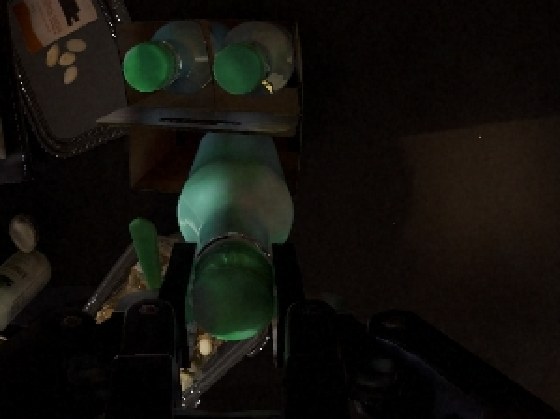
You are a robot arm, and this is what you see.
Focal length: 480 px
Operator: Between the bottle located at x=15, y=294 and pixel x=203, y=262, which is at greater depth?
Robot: The bottle located at x=15, y=294
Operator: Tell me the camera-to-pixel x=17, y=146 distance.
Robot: Approx. 38.6 centimeters
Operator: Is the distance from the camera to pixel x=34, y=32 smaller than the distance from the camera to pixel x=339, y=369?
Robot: Nope
